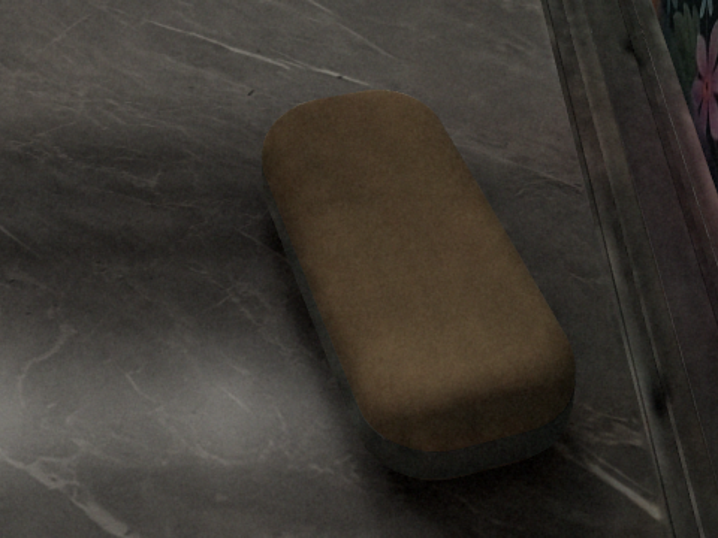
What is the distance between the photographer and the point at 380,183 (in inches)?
18.74

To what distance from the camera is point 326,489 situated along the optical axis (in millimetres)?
432

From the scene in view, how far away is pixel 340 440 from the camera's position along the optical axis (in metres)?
0.447

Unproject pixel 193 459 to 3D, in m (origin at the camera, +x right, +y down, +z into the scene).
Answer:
(-0.057, 0.065, 0.441)

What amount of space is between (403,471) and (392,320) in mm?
50

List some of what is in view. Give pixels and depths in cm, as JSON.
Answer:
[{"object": "beige oblong case", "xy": [431, 350], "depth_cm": 41.6}]

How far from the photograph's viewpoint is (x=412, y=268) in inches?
17.45

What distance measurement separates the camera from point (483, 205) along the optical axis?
473 millimetres

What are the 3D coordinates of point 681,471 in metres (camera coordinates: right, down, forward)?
(0.116, 0.073, 0.462)

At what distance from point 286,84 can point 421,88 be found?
2.48 inches

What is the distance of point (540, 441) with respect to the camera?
42.4 centimetres

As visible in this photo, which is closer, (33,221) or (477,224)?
(477,224)

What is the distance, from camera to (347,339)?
16.97 inches

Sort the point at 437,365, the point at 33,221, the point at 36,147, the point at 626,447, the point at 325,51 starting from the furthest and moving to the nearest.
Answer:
the point at 325,51, the point at 36,147, the point at 33,221, the point at 626,447, the point at 437,365

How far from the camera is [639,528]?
1.380 ft

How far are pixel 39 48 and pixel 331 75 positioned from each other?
0.470 feet

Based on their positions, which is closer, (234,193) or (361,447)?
(361,447)

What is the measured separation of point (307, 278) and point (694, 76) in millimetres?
300
